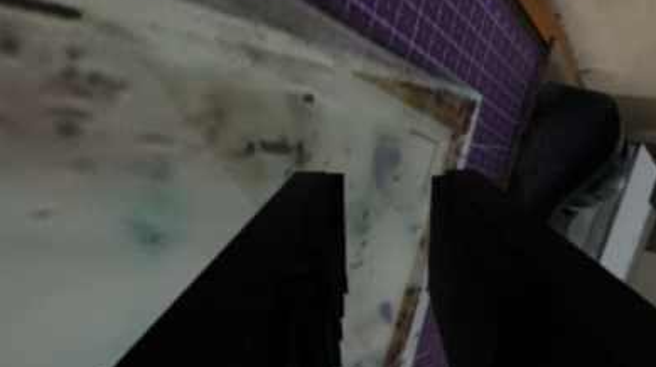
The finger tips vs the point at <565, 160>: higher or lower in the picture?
Lower
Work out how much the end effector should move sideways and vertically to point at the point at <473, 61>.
Right: 3.9 centimetres / up: 3.9 centimetres
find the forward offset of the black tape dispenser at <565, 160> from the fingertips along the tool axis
11.4 centimetres
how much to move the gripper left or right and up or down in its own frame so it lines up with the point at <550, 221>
Right: 9.2 centimetres / down: 3.9 centimetres
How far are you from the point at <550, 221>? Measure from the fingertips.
14.8 centimetres
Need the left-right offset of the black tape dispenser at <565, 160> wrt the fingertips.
Right: 9.6 centimetres
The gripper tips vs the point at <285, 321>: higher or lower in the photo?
Higher
